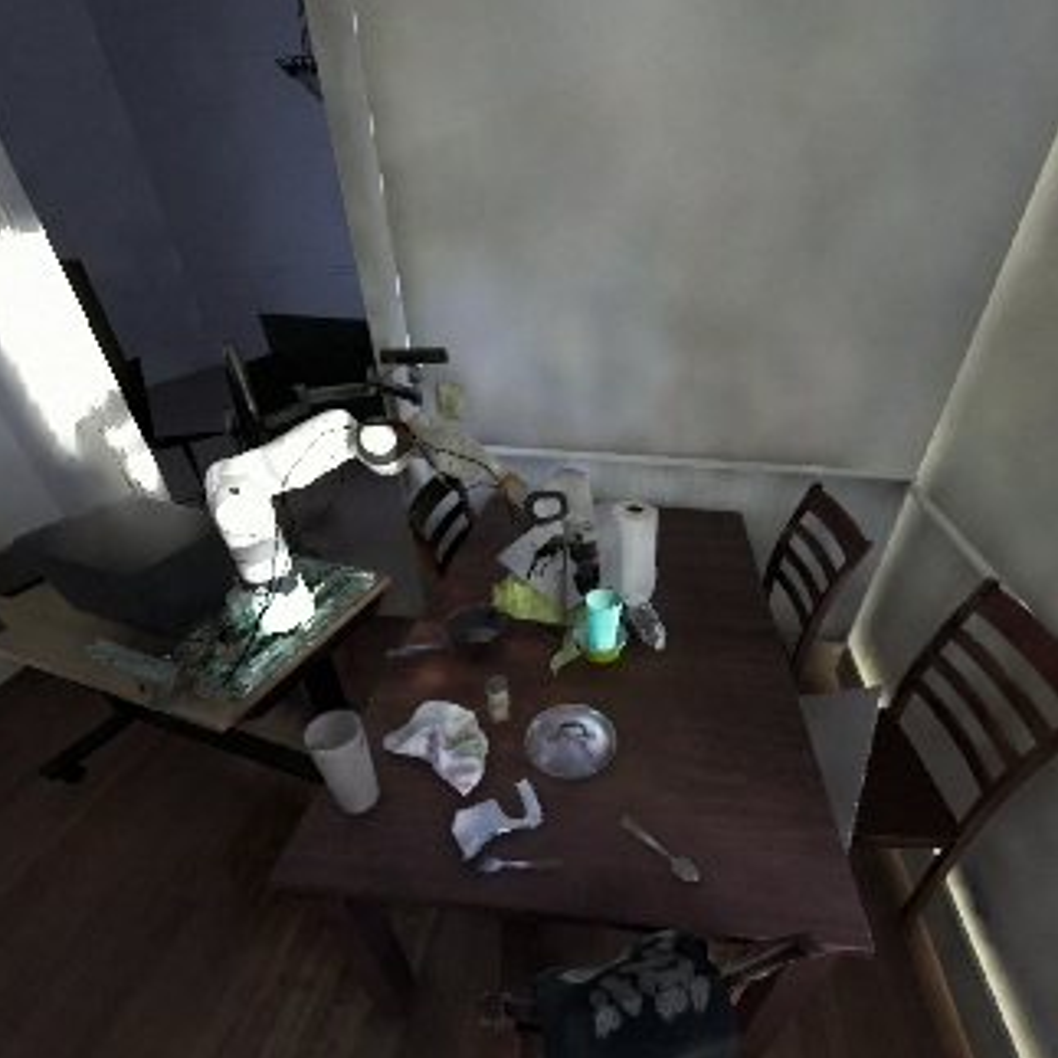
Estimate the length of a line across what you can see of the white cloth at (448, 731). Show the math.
Real size ~ 13.6 cm
Opposite edges: (429, 763), (463, 707)
Size in the image = sqrt((463 - 429)**2 + (763 - 707)**2) = 66 px
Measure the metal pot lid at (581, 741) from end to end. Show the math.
Real size ~ 19.4 cm
Opposite edges: (524, 741), (614, 741)
Size in the image = 614 - 524 = 90 px
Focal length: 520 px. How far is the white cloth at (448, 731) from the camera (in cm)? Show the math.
Distance = focal length * real size / size in the image = 520 * 13.6 / 66 = 107.2 cm
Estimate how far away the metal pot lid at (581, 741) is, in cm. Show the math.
Distance = focal length * real size / size in the image = 520 * 19.4 / 90 = 112.1 cm
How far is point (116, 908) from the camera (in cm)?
153.2
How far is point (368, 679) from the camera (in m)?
2.303
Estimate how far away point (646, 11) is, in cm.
129.2
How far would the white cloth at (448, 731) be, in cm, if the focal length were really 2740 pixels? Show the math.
Distance = focal length * real size / size in the image = 2740 * 13.6 / 66 = 564.6 cm
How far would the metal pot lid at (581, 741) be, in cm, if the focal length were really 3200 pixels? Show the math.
Distance = focal length * real size / size in the image = 3200 * 19.4 / 90 = 689.8 cm
